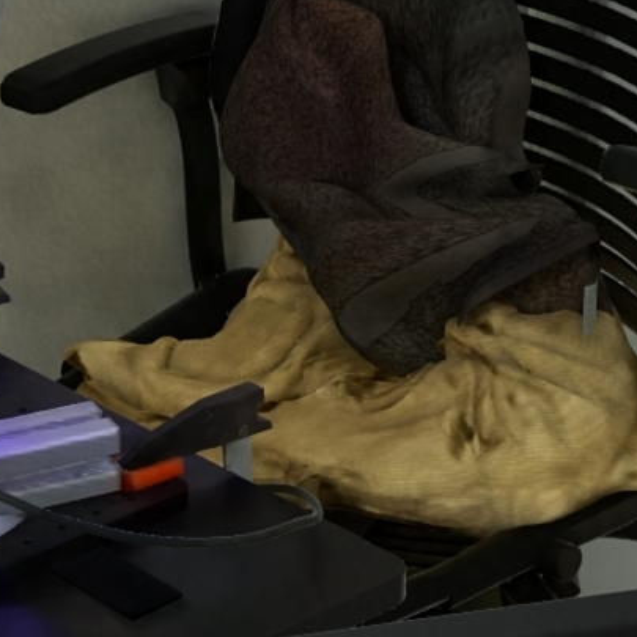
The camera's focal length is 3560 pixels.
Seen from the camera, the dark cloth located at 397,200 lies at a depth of 2.67 m.
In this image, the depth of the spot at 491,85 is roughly 2.72 m.
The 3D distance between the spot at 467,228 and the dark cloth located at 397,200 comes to 0.08 m.
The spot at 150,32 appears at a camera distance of 2.79 m.
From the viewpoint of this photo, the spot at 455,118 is 2.72 m away.
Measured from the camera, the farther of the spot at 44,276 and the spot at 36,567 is the spot at 44,276.
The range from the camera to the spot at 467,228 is 2.61 m.
